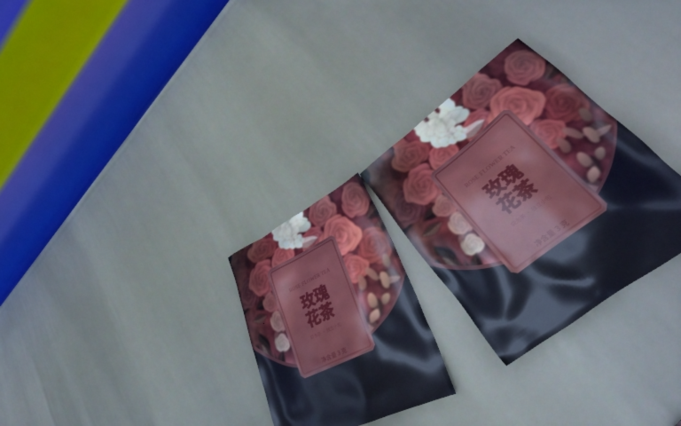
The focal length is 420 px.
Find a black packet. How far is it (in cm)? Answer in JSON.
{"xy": [332, 353], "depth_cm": 17.3}
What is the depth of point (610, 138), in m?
0.142
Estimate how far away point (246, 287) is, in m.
0.201
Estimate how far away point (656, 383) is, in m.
0.129
